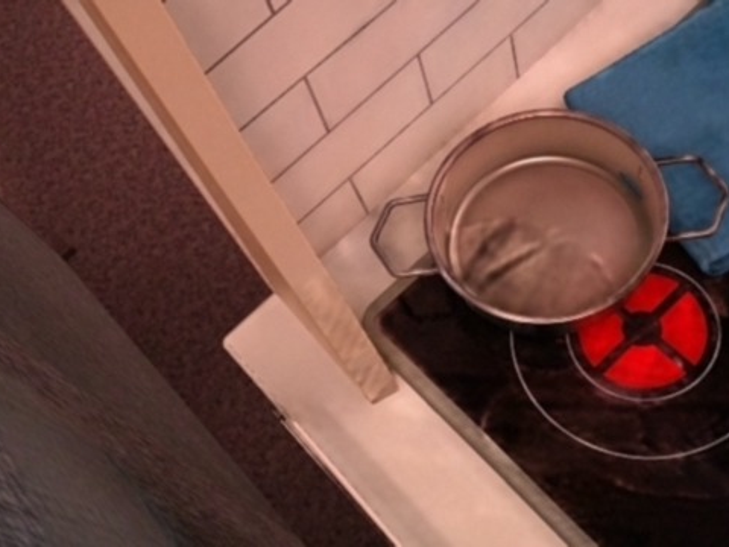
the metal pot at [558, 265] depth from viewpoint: 44.4 cm.
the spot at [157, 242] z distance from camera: 126.8 cm.
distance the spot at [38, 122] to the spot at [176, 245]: 30.0 cm.
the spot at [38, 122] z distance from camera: 138.9 cm.
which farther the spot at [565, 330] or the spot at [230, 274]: The spot at [230, 274].
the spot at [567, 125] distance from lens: 44.4 cm.
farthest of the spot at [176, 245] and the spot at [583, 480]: The spot at [176, 245].
